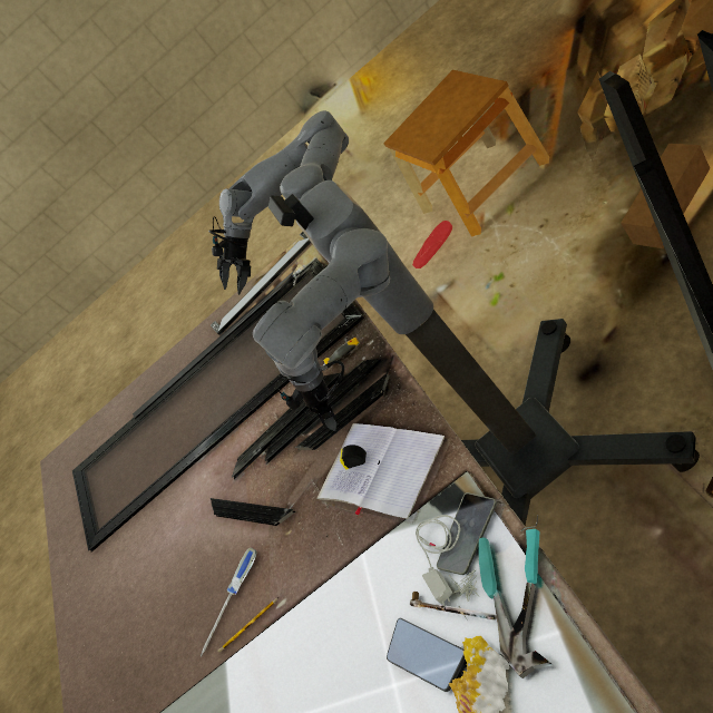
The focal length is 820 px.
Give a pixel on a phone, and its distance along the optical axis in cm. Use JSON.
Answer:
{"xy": [432, 662], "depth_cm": 155.9}

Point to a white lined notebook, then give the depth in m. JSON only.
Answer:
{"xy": [398, 456], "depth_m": 1.910}

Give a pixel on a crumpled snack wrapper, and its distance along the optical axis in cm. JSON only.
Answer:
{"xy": [486, 687], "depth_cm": 145.6}

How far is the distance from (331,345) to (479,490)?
0.729 metres

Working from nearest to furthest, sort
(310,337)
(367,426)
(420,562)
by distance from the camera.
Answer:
(310,337) → (420,562) → (367,426)

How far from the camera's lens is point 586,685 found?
139.0 cm

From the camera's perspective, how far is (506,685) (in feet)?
4.779

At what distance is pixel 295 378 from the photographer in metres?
1.952

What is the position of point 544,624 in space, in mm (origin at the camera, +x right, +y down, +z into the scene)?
(344, 490, 1493)

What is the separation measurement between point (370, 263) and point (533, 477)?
3.638 ft

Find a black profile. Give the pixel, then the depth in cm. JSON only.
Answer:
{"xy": [362, 400], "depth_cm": 209.2}

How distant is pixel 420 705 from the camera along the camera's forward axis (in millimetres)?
1537

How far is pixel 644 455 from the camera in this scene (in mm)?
2394

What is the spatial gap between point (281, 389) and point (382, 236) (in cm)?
71.2

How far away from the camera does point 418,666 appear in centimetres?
157.1

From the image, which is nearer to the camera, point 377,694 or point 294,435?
point 377,694

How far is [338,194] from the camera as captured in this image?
190.1 centimetres

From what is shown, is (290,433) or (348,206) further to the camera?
(290,433)

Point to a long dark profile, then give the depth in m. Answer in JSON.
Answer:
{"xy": [289, 416], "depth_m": 2.218}

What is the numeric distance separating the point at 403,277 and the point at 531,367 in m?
0.977

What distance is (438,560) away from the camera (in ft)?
5.530

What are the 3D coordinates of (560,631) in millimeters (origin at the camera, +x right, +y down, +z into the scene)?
(368, 494, 1469)
